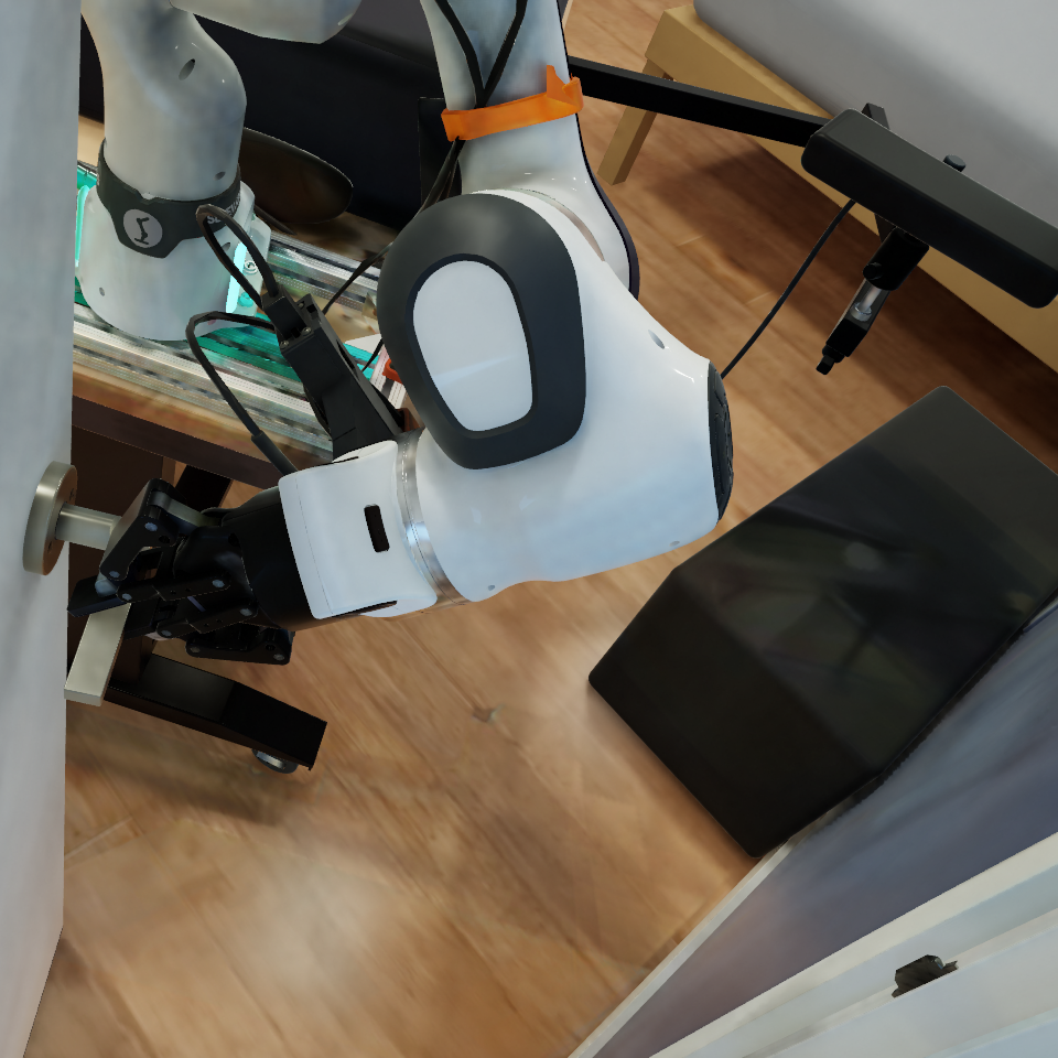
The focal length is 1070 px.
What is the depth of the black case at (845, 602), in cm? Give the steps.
Real size ≈ 38.6 cm
Opposite edges: (755, 512), (947, 704)
Size in pixels = √((947 - 755)² + (704 - 512)²) = 272 px
Depth = focal length × real size / size in pixels = 1070 × 38.6 / 272 = 151.8 cm
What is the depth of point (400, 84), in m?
1.093
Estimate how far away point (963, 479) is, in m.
1.864
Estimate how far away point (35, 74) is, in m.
0.409
